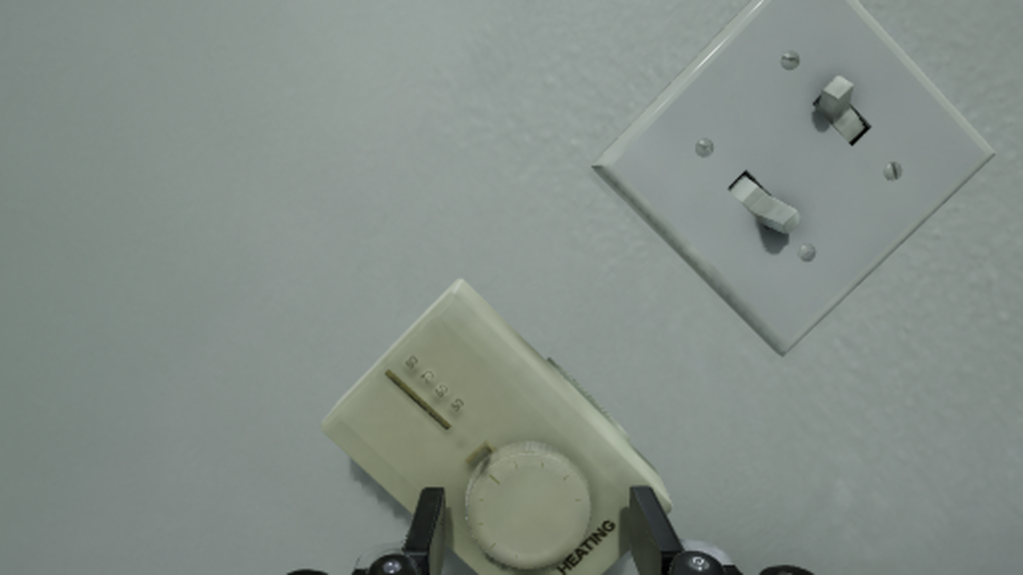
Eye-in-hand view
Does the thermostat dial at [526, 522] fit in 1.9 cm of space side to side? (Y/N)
N.
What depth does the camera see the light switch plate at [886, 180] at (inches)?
The light switch plate at [886, 180] sits 8.5 in from the camera.
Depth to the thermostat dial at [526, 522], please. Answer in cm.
The camera sees the thermostat dial at [526, 522] at a depth of 18.7 cm.
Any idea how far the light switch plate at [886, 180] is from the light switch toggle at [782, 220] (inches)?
The light switch plate at [886, 180] and the light switch toggle at [782, 220] are 2.0 in apart.
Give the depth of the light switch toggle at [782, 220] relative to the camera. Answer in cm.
The camera sees the light switch toggle at [782, 220] at a depth of 20.6 cm.
